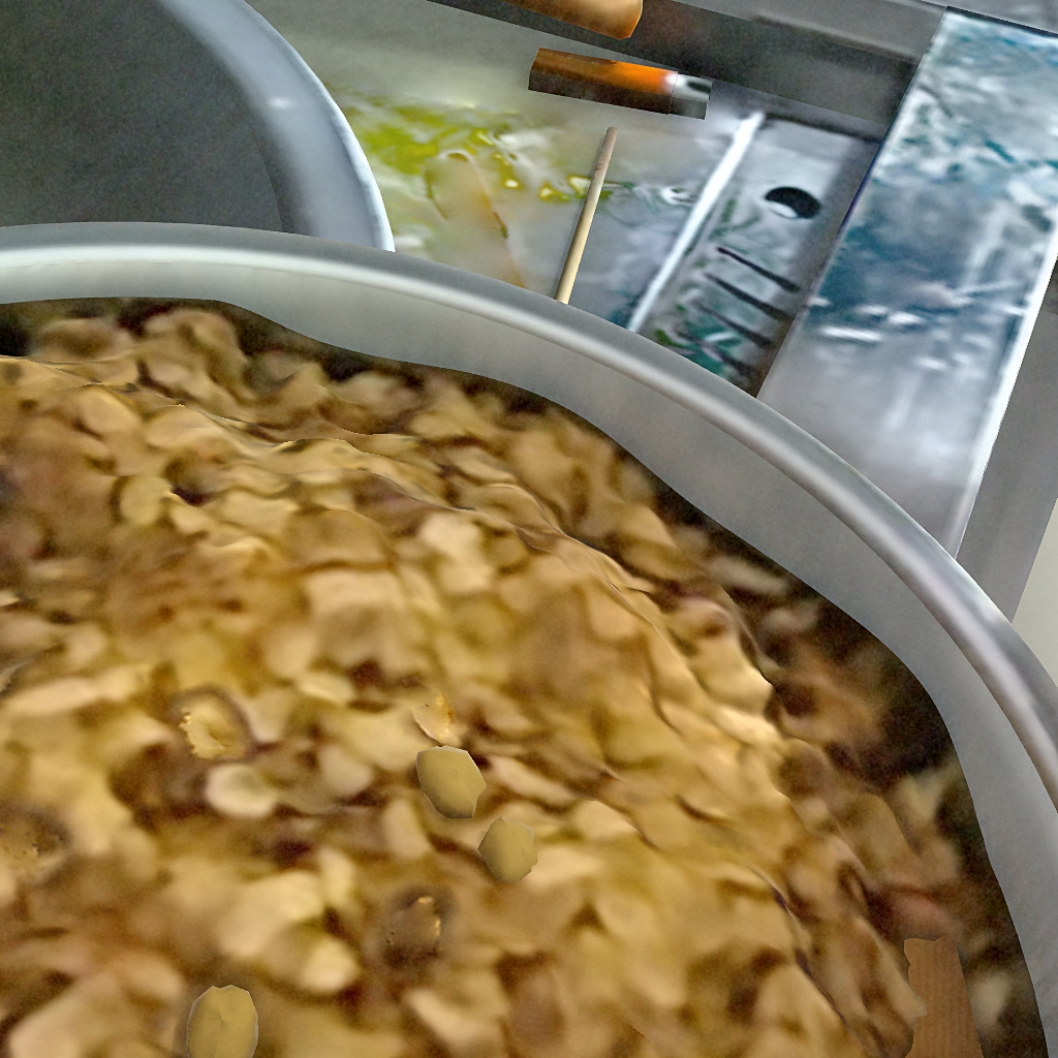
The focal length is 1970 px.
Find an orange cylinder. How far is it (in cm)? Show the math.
Position in the image: (553, 63)
Endpoints: (531, 68), (709, 99)
Size in pixels = √((709 − 531)² + (99 − 68)²) = 181 px
Actual size ≈ 8.1 cm
Depth = focal length × actual size / size in pixels = 1970 × 8.1 / 181 = 88.2 cm
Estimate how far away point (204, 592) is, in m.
0.384
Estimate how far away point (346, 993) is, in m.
0.330
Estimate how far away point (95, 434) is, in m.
0.417
